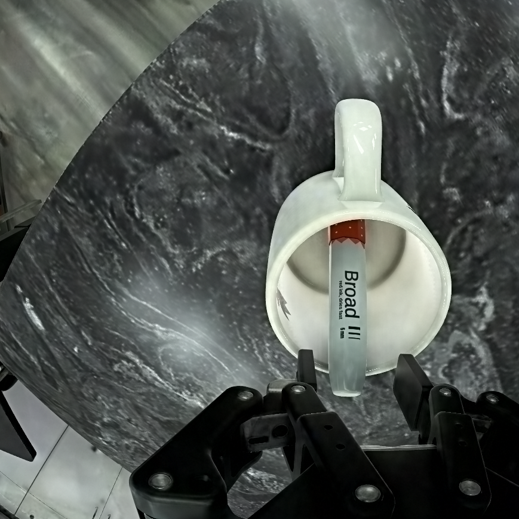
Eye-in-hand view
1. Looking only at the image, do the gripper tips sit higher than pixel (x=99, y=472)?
Yes
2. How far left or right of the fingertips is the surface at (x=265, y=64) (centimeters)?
Left 5.0 cm
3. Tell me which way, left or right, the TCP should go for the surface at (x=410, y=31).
Right
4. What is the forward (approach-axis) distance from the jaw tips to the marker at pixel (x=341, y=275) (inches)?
1.2 in
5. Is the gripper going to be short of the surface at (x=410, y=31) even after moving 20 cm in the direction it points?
No
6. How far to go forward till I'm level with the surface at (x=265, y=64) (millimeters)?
76 mm
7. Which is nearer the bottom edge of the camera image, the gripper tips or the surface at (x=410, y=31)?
The gripper tips
